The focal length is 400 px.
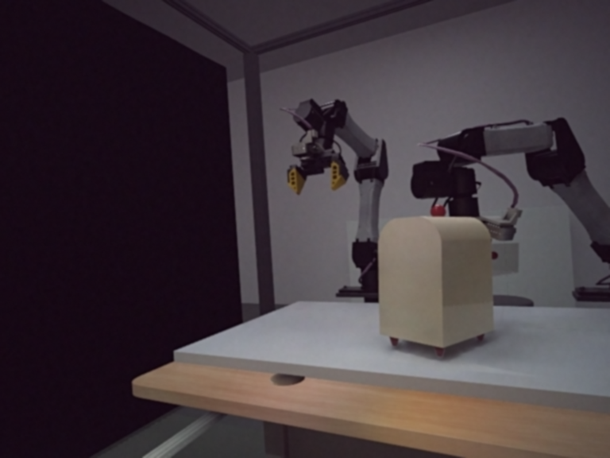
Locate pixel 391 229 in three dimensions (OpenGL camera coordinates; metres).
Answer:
(0.145, -0.001, -0.665)

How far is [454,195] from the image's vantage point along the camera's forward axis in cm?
78.9

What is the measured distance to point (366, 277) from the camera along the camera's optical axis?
3.901 feet

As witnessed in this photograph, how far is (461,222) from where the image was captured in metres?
0.66

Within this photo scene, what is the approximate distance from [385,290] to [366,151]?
0.63 m

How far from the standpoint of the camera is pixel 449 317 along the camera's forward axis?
59.9cm

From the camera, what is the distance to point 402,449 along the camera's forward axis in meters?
0.74

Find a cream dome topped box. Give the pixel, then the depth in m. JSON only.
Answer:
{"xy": [418, 261], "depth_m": 0.622}

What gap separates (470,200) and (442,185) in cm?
6.7

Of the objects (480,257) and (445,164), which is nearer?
(480,257)

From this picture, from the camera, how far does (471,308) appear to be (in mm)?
639

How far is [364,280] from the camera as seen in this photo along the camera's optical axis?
1.20 m

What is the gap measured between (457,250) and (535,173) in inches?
16.61

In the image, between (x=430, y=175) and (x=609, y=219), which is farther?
(x=609, y=219)

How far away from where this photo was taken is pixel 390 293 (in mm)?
665

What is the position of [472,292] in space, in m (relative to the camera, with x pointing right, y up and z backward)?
(0.270, -0.102, -0.642)

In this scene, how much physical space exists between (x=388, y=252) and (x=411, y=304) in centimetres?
9.2
